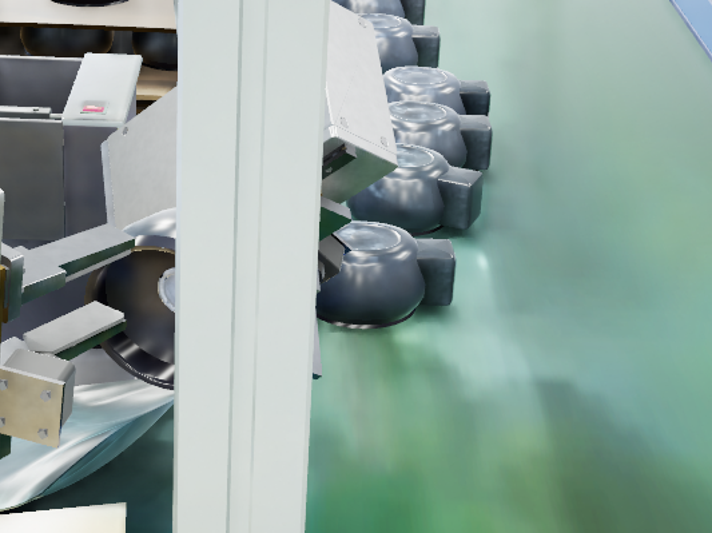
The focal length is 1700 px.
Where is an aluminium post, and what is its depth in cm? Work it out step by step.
Pixel: (243, 445)
Edges: (175, 266), (316, 267)
Apparent span = √((316 - 175)² + (267 - 266)²) = 141 px
Real span ≈ 4.1 cm
Distance from the camera = focal length × real span / apparent span = 1700 × 4.1 / 141 = 49.4 cm
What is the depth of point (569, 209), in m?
1.28
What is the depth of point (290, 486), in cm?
52.8
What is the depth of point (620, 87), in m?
1.55
